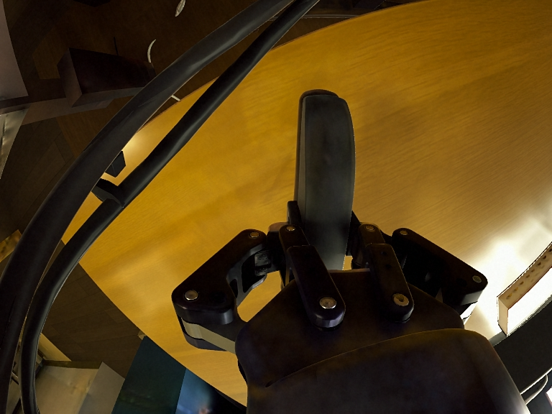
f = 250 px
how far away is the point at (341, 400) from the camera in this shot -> It's roughly 3.3 centimeters from the lens.
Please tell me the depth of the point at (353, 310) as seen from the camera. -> About 7.9 centimeters from the camera.
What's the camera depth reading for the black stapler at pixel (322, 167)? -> Around 12.6 centimeters.
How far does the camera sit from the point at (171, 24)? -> Somewhere near 75.7 centimeters.
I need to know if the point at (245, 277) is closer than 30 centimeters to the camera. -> Yes.
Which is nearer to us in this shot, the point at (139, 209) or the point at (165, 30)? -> Going with the point at (139, 209).
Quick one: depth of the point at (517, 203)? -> 26.6 centimeters.
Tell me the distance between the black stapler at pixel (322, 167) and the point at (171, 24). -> My estimate is 105.1 centimeters.
